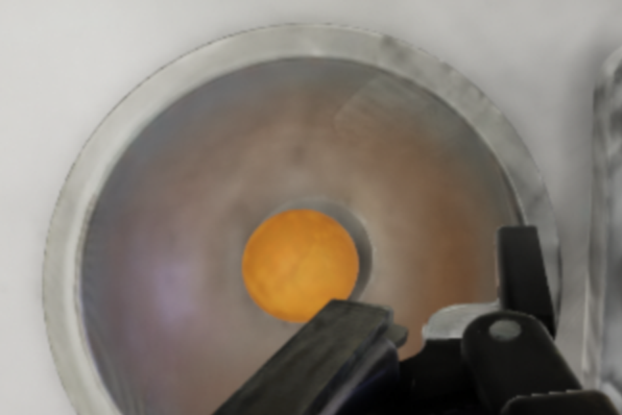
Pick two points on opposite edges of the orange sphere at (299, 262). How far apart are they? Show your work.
Actual size ~ 4.1 cm
Endpoints: (247, 292), (349, 234)
Size in the image = sqrt((349 - 247)**2 + (292 - 234)**2) = 117 px
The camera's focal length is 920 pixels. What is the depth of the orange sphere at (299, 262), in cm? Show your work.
Distance = focal length * actual size / size in the image = 920 * 4.1 / 117 = 32.2 cm
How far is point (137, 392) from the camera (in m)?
0.300
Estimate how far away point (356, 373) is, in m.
0.112
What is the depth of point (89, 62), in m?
0.290
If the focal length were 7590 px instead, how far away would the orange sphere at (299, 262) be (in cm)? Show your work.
Distance = focal length * actual size / size in the image = 7590 * 4.1 / 117 = 266.0 cm
